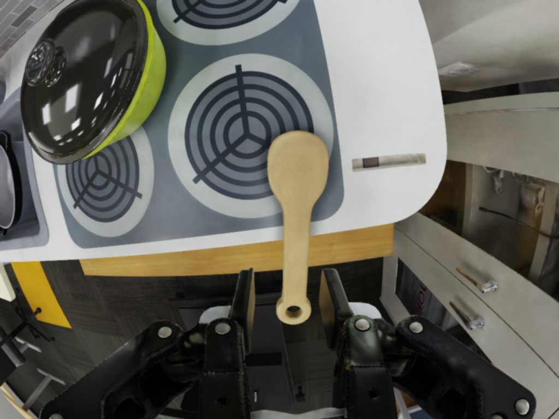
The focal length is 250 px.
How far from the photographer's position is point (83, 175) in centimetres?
16.8

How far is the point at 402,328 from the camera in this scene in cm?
6.8

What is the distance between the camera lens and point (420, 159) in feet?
0.57

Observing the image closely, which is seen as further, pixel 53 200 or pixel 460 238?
pixel 460 238

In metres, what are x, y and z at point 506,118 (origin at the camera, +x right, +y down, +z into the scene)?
(0.425, -0.170, 0.300)

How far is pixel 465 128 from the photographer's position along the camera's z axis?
1.417 feet

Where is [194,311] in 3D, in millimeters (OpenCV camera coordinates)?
(-394, 469, 1027)

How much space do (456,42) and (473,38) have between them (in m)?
0.04

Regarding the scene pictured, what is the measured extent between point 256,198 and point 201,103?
0.08 metres

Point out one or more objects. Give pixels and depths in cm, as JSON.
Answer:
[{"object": "wooden utensil", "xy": [305, 179], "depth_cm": 15.9}, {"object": "black lid", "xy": [84, 60], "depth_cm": 8.4}]

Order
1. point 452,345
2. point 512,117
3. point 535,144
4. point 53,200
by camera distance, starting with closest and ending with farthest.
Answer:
point 452,345
point 53,200
point 535,144
point 512,117

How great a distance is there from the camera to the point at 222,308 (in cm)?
9.1

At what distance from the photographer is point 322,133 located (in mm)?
161

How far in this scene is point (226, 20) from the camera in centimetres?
13.9

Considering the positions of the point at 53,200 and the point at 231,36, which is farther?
the point at 53,200

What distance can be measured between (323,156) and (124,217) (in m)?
0.16

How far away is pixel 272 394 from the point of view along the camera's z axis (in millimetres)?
1072

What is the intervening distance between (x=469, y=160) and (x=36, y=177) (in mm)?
750
